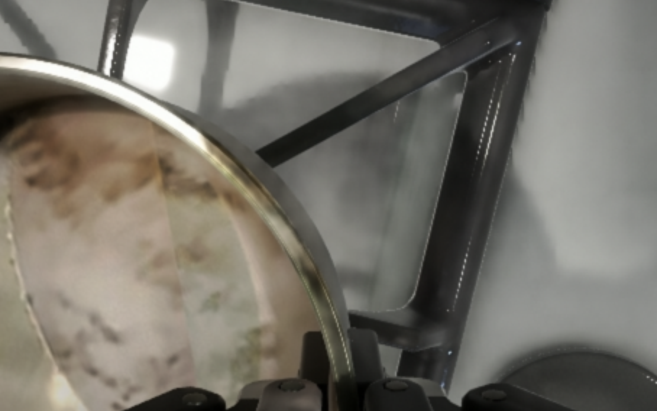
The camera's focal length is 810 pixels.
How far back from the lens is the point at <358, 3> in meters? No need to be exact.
0.27 m
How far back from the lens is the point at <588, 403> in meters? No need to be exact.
0.28 m
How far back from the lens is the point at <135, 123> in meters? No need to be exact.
0.22 m
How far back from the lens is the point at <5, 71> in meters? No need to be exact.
0.17 m
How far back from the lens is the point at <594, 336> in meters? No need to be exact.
0.28 m
